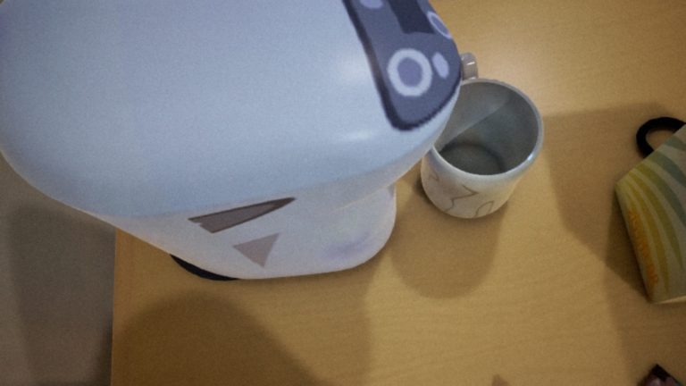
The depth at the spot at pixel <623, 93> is 455mm.
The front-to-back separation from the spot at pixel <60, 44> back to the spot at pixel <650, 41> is 229mm.
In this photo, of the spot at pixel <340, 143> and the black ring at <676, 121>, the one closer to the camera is the spot at pixel <340, 143>.
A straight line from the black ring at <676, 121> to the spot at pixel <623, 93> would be 55mm long.
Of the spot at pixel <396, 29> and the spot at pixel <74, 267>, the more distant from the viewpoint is the spot at pixel <74, 267>.
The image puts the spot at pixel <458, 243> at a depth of 421mm.
